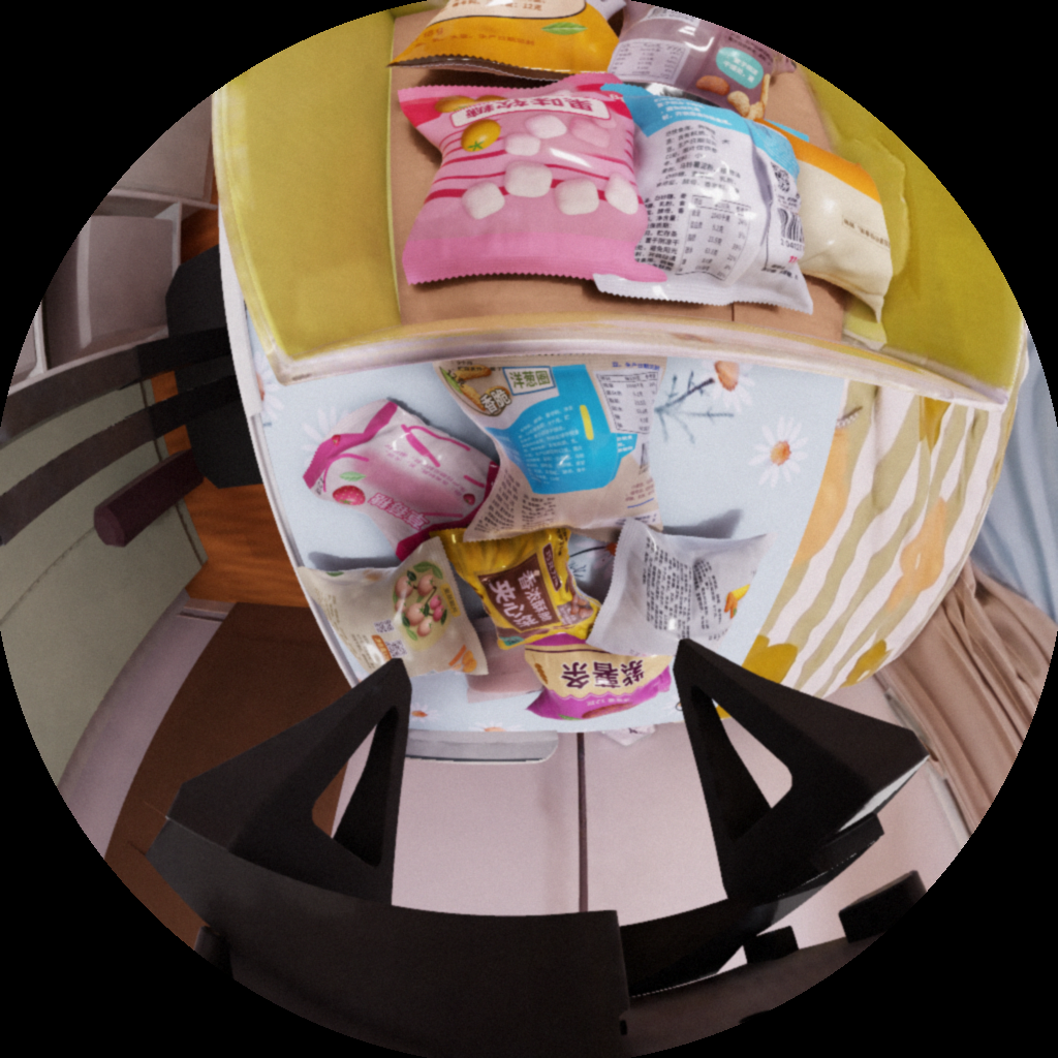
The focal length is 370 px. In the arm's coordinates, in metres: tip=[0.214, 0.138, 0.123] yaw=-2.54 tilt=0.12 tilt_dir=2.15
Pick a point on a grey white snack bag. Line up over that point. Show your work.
Grey white snack bag: at (668, 597)
Spot straight below the gripper: (531, 525)
Offset right in the picture ≈ 0.071 m
Offset up in the picture ≈ -0.041 m
Picture right, in the arm's axes = (cos(yaw), sin(yaw)) = (cos(-2.54), sin(-2.54)) = (-0.824, -0.566)
Picture up, in the arm's axes = (-sin(yaw), cos(yaw)) = (0.566, -0.824)
Move = offset right × picture right + offset up × picture up = 0.071 × (-0.824, -0.566) + (-0.041) × (0.566, -0.824) = (-0.082, -0.006) m
Goal = tip + move = (0.214, 0.138) + (-0.082, -0.006) = (0.132, 0.132) m
Distance to move = √((-0.082)² + (-0.006)²) = 0.082 m
Lined up already (within 0.02 m)? 0.082 ≥ 0.02, so no
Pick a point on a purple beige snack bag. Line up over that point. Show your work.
Purple beige snack bag: at (573, 682)
Spot straight below the gripper: (531, 525)
Offset right in the picture ≈ 0.023 m
Offset up in the picture ≈ -0.131 m
Picture right, in the arm's axes = (cos(yaw), sin(yaw)) = (cos(-2.54), sin(-2.54)) = (-0.824, -0.566)
Picture up, in the arm's axes = (-sin(yaw), cos(yaw)) = (0.566, -0.824)
Move = offset right × picture right + offset up × picture up = 0.023 × (-0.824, -0.566) + (-0.131) × (0.566, -0.824) = (-0.093, 0.095) m
Goal = tip + move = (0.214, 0.138) + (-0.093, 0.095) = (0.121, 0.233) m
Distance to move = √((-0.093)² + 0.095²) = 0.133 m
Lined up already (within 0.02 m)? 0.133 ≥ 0.02, so no
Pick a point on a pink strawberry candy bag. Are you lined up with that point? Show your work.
Pink strawberry candy bag: at (377, 457)
Spot straight below the gripper: (531, 525)
Offset right in the picture ≈ -0.079 m
Offset up in the picture ≈ 0.034 m
Picture right, in the arm's axes = (cos(yaw), sin(yaw)) = (cos(-2.54), sin(-2.54)) = (-0.824, -0.566)
Picture up, in the arm's axes = (-sin(yaw), cos(yaw)) = (0.566, -0.824)
Move = offset right × picture right + offset up × picture up = -0.079 × (-0.824, -0.566) + 0.034 × (0.566, -0.824) = (0.084, 0.017) m
Goal = tip + move = (0.214, 0.138) + (0.084, 0.017) = (0.298, 0.155) m
Distance to move = √(0.084² + 0.017²) = 0.086 m
Lined up (within 0.02 m)? 0.086 ≥ 0.02, so no
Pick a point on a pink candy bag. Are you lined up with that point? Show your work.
Pink candy bag: at (576, 147)
Spot straight below the gripper: (531, 525)
Offset right in the picture ≈ 0.023 m
Offset up in the picture ≈ 0.163 m
Picture right, in the arm's axes = (cos(yaw), sin(yaw)) = (cos(-2.54), sin(-2.54)) = (-0.824, -0.566)
Picture up, in the arm's axes = (-sin(yaw), cos(yaw)) = (0.566, -0.824)
Move = offset right × picture right + offset up × picture up = 0.023 × (-0.824, -0.566) + 0.163 × (0.566, -0.824) = (0.073, -0.147) m
Goal = tip + move = (0.214, 0.138) + (0.073, -0.147) = (0.287, -0.009) m
Distance to move = √(0.073² + (-0.147)²) = 0.164 m
Lined up (within 0.02 m)? 0.164 ≥ 0.02, so no
